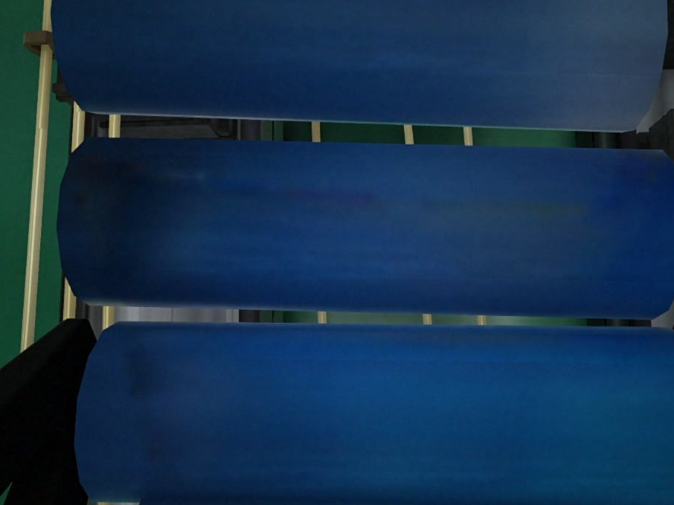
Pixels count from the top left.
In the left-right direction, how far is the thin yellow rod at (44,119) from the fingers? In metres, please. 0.085 to the left
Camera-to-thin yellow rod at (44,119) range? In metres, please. 0.172
